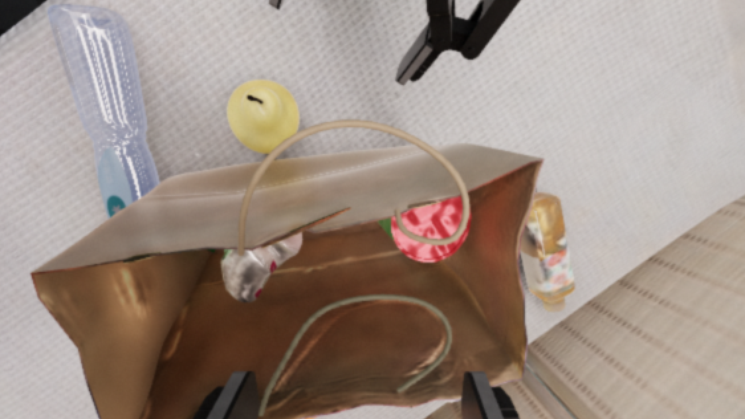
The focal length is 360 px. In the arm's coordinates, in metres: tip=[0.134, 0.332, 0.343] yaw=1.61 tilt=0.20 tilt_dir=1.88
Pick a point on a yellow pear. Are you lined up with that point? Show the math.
Yellow pear: at (277, 117)
Going straight down, the gripper lands at: (323, 207)
Error right in the image ≈ -0.044 m
Error up in the image ≈ 0.109 m
Image right, in the arm's axes = (cos(yaw), sin(yaw)) = (cos(1.61), sin(1.61)) = (-0.039, 0.999)
Image up, in the arm's axes = (-sin(yaw), cos(yaw)) = (-0.999, -0.039)
Move = error right * image right + error up * image up = -0.044 * (-0.039, 0.999) + 0.109 * (-0.999, -0.039) = (-0.107, -0.048) m
Goal = tip + move = (0.134, 0.332) + (-0.107, -0.048) = (0.027, 0.284) m
Distance to move = sqrt((-0.107)^2 + (-0.048)^2) = 0.117 m
Lined up (within 0.02 m)? 0.117 >= 0.02, so no
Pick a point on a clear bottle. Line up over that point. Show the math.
Clear bottle: at (113, 84)
Going straight down, the gripper lands at: (323, 207)
Error right in the image ≈ -0.193 m
Error up in the image ≈ 0.139 m
Image right, in the arm's axes = (cos(yaw), sin(yaw)) = (cos(1.61), sin(1.61)) = (-0.039, 0.999)
Image up, in the arm's axes = (-sin(yaw), cos(yaw)) = (-0.999, -0.039)
Move = error right * image right + error up * image up = -0.193 * (-0.039, 0.999) + 0.139 * (-0.999, -0.039) = (-0.131, -0.198) m
Goal = tip + move = (0.134, 0.332) + (-0.131, -0.198) = (0.003, 0.134) m
Distance to move = sqrt((-0.131)^2 + (-0.198)^2) = 0.237 m
Lined up before the move (within 0.02 m)? 0.237 >= 0.02, so no
